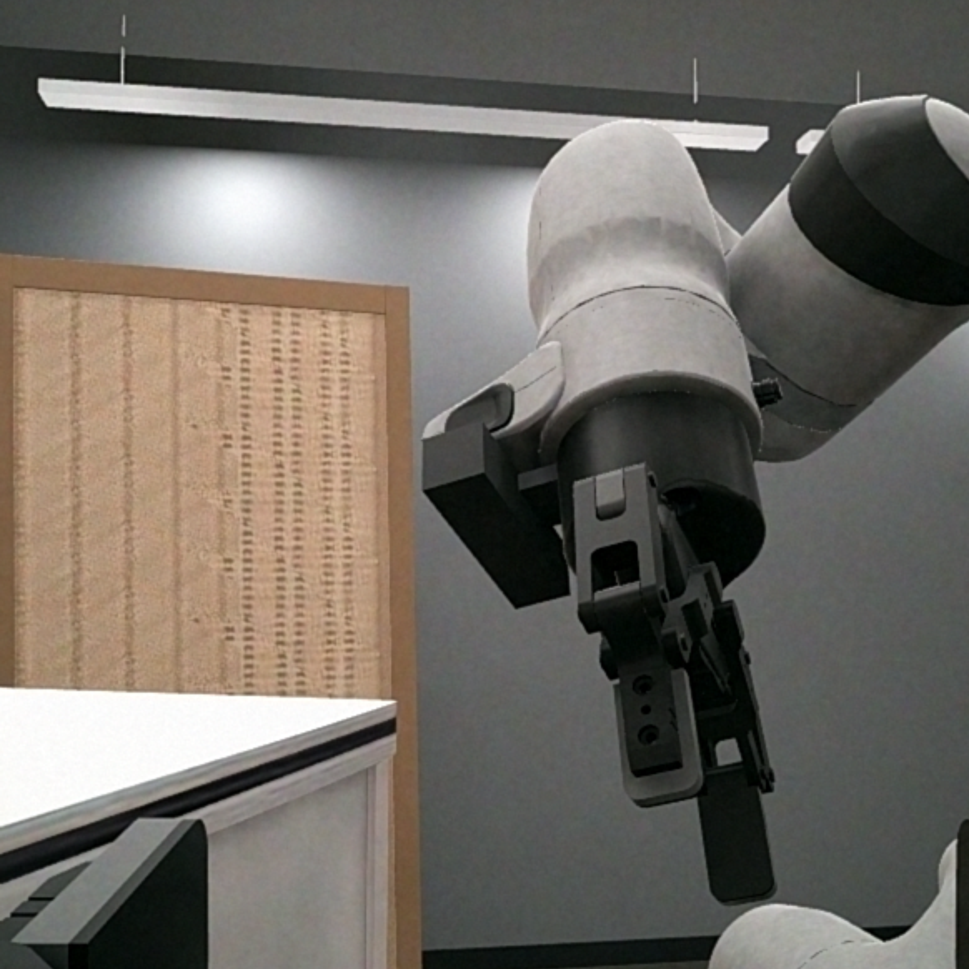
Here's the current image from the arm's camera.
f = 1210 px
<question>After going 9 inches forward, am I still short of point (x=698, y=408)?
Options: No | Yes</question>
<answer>Yes</answer>
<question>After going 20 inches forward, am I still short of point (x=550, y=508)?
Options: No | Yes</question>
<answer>No</answer>
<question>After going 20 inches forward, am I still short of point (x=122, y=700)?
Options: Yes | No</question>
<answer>No</answer>
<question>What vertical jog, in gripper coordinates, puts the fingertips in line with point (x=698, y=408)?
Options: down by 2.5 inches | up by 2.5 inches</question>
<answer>up by 2.5 inches</answer>
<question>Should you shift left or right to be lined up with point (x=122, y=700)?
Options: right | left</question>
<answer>left</answer>
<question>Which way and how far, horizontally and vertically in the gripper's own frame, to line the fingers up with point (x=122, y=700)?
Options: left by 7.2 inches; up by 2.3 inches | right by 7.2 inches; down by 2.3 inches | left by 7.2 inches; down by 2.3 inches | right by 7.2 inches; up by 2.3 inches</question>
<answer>left by 7.2 inches; down by 2.3 inches</answer>
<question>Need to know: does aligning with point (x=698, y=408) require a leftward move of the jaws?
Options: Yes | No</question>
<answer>No</answer>
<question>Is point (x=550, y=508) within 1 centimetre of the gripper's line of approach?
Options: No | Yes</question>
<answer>No</answer>
